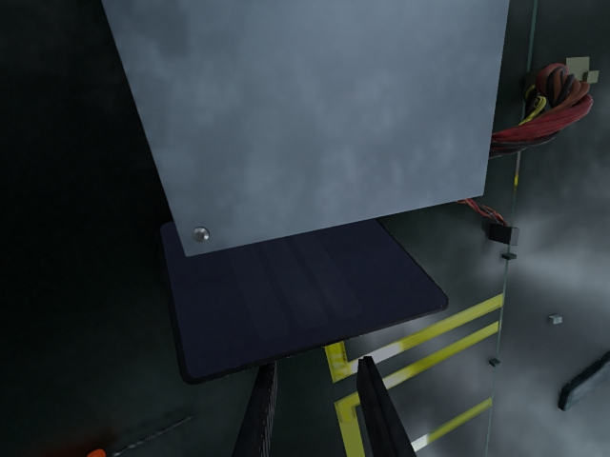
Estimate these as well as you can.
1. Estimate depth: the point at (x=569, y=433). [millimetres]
504 mm.
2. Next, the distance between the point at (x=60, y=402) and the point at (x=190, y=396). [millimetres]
91 mm.
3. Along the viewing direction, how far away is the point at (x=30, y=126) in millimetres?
114 mm.
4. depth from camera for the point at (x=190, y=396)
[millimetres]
186 mm.
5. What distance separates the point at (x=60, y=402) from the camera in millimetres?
156 mm.
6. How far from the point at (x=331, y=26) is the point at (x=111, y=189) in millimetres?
155 mm.
